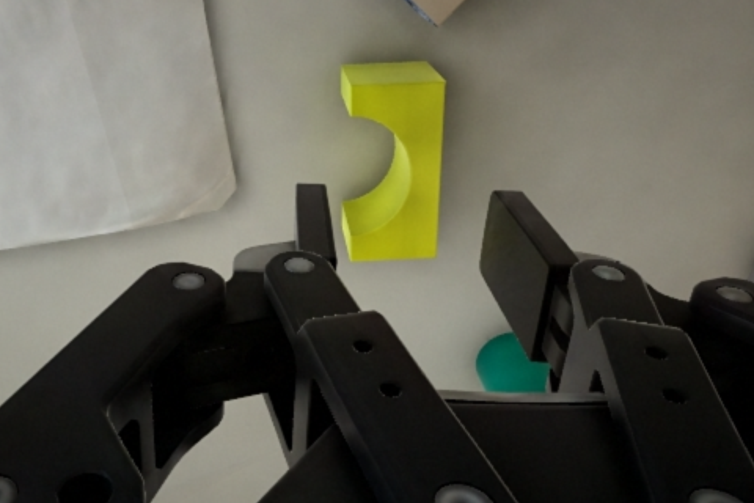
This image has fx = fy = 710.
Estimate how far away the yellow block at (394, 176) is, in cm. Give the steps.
Real size ≈ 6.5 cm
Edges: (393, 63), (395, 259)
Apparent size = √((395 - 393)² + (259 - 63)²) = 196 px
Depth = focal length × real size / apparent size = 710 × 6.5 / 196 = 23.5 cm
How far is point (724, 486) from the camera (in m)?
0.072
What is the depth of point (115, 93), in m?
0.239
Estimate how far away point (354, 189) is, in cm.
26.0
